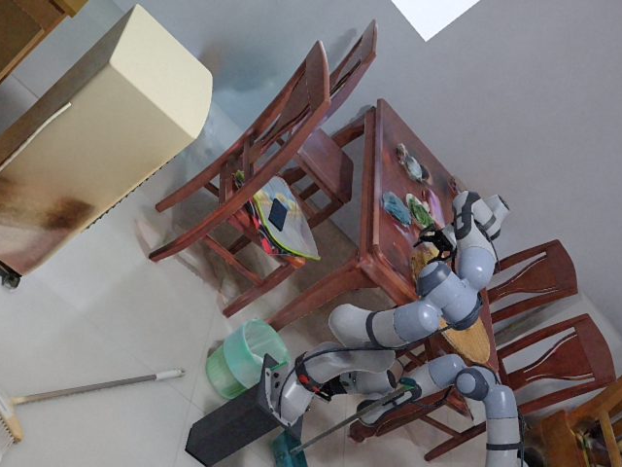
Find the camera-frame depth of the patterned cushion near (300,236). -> 11 feet
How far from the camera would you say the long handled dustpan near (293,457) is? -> 10 feet
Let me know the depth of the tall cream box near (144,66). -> 8 feet
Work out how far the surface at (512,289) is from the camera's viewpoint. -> 14 feet
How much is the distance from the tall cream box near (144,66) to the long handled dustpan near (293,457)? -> 5 feet
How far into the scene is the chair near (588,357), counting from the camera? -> 13 feet
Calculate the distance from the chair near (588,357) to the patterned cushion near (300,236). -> 5 feet
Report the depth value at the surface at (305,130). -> 10 feet
